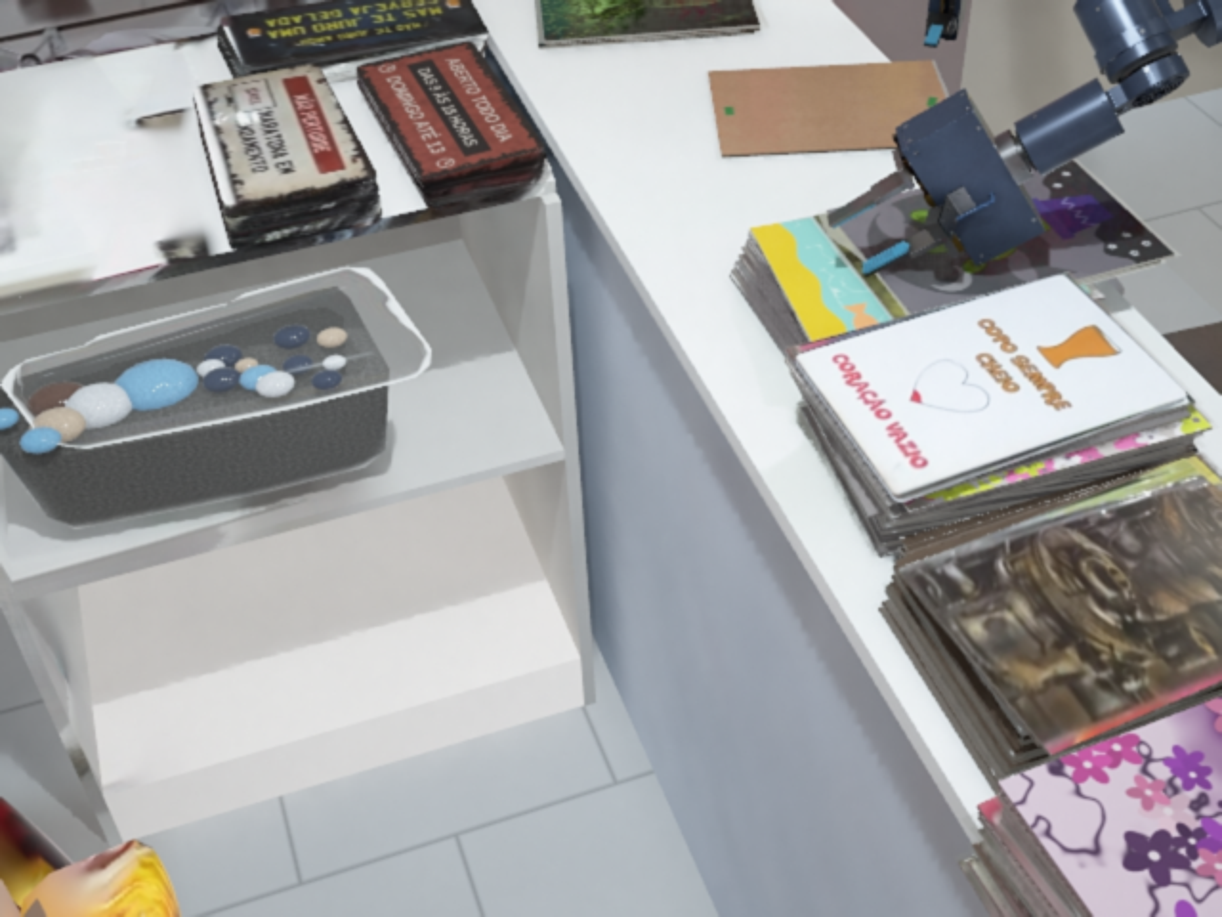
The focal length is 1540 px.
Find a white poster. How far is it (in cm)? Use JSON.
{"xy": [1043, 367], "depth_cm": 136.8}
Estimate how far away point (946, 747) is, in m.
1.205
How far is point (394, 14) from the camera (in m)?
2.125
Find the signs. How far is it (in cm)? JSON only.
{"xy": [321, 201], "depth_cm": 179.2}
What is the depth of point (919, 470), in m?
1.278
